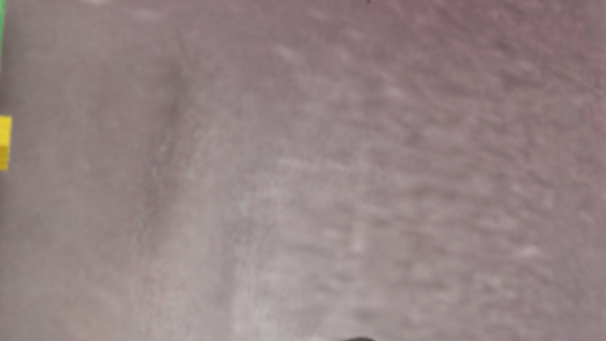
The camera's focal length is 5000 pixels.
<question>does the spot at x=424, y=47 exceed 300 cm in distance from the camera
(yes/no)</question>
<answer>No.</answer>
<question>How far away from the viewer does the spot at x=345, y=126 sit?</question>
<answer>Approx. 178 cm.</answer>
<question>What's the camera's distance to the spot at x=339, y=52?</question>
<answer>Approx. 179 cm.</answer>
